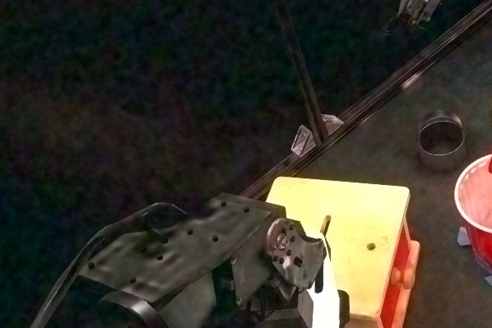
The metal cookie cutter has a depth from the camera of 84 cm.
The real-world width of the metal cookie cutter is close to 6 cm.
